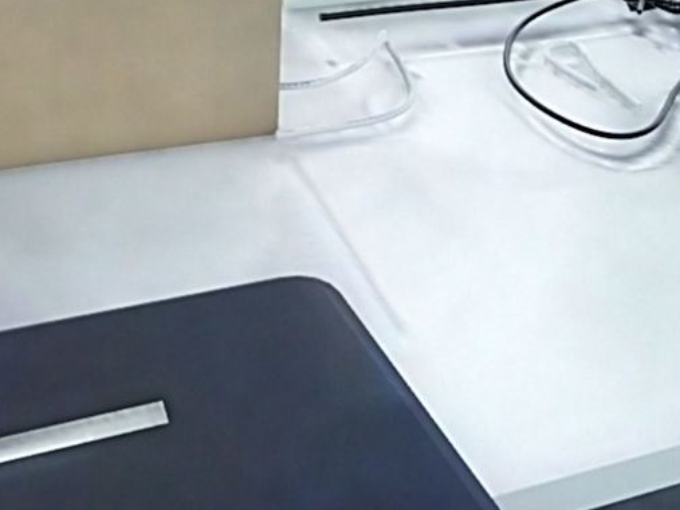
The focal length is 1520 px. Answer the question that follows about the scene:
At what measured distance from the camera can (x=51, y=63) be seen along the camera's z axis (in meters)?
0.88

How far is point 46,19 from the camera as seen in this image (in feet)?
2.85

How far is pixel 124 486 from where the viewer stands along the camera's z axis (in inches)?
23.22

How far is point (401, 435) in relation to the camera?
62.2 cm

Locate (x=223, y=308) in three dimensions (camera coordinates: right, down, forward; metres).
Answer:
(-0.052, 0.024, 0.694)

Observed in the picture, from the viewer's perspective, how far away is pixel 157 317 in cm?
68.6

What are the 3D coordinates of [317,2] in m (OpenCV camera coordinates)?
(-0.017, -0.189, 1.140)

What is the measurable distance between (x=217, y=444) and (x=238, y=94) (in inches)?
14.51

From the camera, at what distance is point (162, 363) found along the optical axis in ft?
2.16

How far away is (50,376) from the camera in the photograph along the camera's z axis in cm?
64.6

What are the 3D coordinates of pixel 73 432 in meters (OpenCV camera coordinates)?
(-0.104, 0.070, 0.615)

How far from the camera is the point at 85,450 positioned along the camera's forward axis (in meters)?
0.61

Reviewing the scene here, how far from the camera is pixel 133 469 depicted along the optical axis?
0.60m
